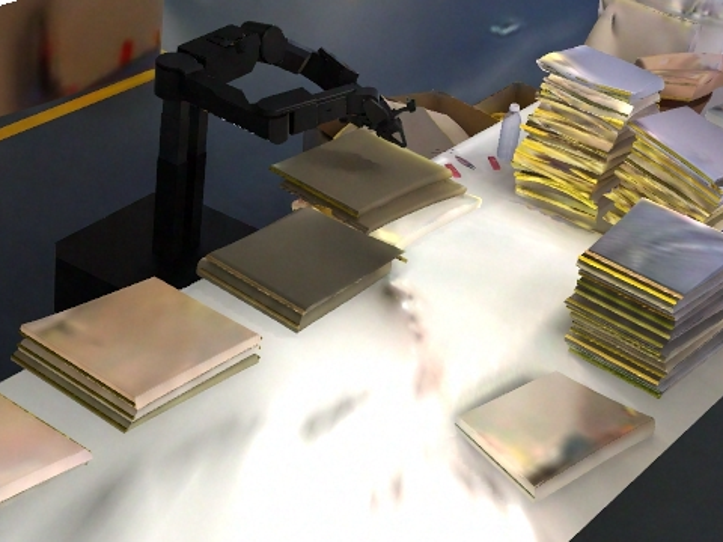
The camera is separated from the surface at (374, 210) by 4.48 metres.
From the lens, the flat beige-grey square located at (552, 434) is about 3.66 metres away.
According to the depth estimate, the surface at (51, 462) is 3.34 metres from the camera.
